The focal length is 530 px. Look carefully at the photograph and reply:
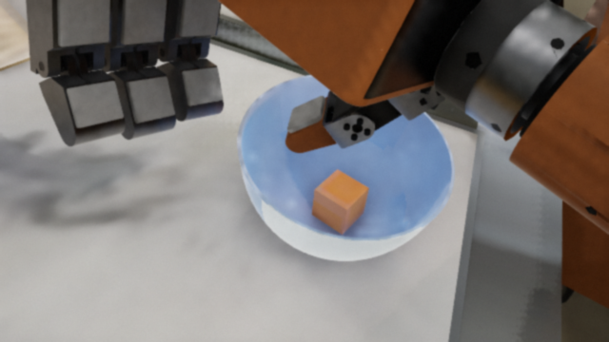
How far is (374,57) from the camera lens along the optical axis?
0.14m

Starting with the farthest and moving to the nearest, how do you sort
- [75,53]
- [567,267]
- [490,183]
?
[567,267], [490,183], [75,53]

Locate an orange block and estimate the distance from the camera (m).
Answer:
[348,193], 0.381 m

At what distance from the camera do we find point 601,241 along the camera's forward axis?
1.892 ft

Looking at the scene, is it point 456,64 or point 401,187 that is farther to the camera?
point 401,187

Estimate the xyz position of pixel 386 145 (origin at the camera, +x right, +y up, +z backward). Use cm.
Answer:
(6.5, 2.0, -41.8)

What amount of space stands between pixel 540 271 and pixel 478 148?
126 millimetres

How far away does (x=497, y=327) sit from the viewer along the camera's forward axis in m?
0.37

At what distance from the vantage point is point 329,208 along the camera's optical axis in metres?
0.38

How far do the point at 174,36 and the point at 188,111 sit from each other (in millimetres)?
44

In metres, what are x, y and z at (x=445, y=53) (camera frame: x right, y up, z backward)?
(0.043, 0.036, -0.160)

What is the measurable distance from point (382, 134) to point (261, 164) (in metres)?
0.10

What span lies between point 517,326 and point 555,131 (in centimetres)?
27.5

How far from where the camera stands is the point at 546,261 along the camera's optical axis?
0.41 metres

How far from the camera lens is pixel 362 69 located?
13.7cm

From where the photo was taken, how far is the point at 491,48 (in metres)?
0.15

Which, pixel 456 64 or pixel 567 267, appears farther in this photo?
pixel 567 267

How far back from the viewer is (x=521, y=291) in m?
0.39
